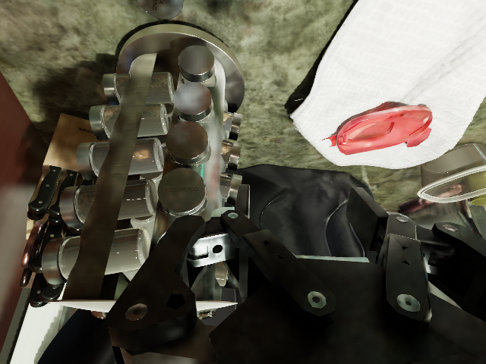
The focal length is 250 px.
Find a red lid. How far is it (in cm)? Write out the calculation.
Position in the image: (405, 128)
Edges: (329, 136), (430, 123)
Size in pixels = sqrt((430 - 329)^2 + (136 - 123)^2) = 102 px
Physical size: about 19.5 cm
Distance = focal length * physical size / size in pixels = 250 * 19.5 / 102 = 47.8 cm
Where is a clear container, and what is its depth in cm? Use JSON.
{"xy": [484, 167], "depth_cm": 54.6}
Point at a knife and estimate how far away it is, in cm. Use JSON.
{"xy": [54, 174], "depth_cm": 41.0}
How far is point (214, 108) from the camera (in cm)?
31.5
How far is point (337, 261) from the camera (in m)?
0.095
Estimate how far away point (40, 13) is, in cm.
31.9
